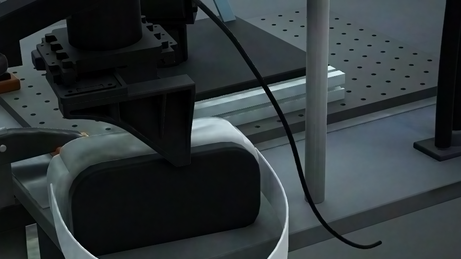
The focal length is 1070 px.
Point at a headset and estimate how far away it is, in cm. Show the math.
Position in the image: (112, 188)
Opposite edges: (59, 242), (288, 205)
Size in pixels = √((288 − 59)² + (242 − 205)²) = 232 px
Actual size ≈ 19.0 cm
Depth = focal length × actual size / size in pixels = 1070 × 19.0 / 232 = 87.6 cm
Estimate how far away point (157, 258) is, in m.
0.857
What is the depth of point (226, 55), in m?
1.124
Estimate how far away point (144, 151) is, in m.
0.859
